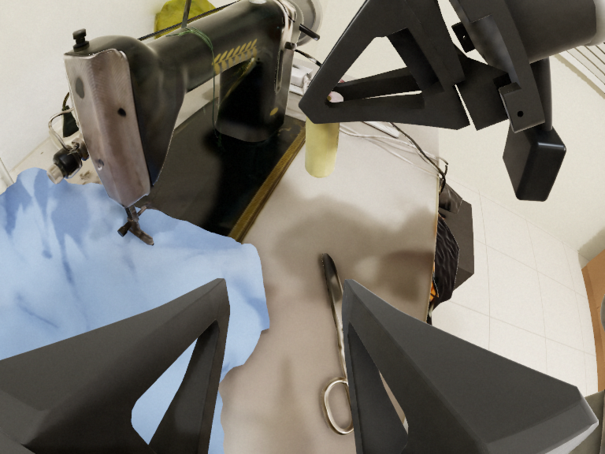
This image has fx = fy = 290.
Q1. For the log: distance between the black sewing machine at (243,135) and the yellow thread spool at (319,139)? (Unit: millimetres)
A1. about 259 millimeters

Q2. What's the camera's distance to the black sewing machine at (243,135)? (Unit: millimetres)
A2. about 388 millimeters

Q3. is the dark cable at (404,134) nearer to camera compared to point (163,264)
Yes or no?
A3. no

